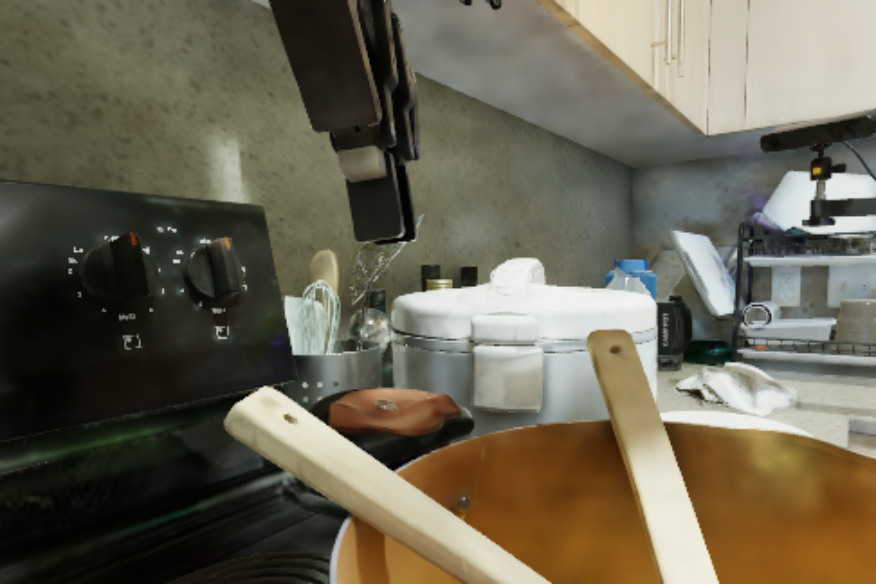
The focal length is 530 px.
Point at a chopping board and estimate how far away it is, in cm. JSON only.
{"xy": [698, 251], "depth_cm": 141.0}
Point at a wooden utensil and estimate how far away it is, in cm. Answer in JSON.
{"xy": [336, 467], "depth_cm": 17.4}
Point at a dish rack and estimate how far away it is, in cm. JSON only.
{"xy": [846, 258], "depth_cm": 120.1}
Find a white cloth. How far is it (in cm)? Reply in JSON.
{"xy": [729, 379], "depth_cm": 99.7}
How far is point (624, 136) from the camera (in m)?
1.304
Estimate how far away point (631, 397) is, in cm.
28.1
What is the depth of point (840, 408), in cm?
97.6
